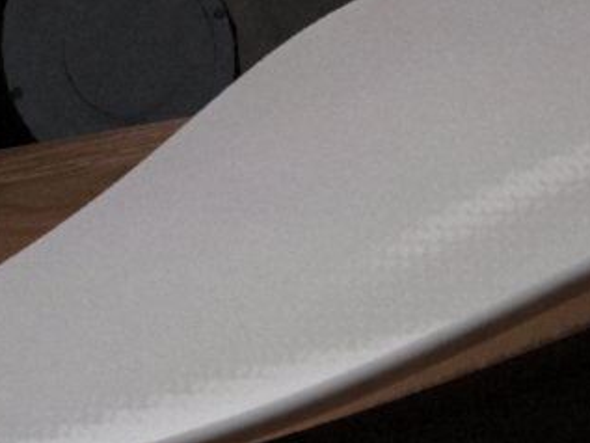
how far point (120,337) from point (468,272)
Use cm. Tell me briefly. Around 5.7 cm.
Say how much deeper point (43,339) sits than point (231,430). Use cm. Tell me briefly. 12.8 cm.
Distance from camera to point (490,214): does it exceed 20 cm? (yes/no) Yes.
How far from the camera would you say point (531,356) is (cm)? Tell me briefly. Approximately 37.3 cm.
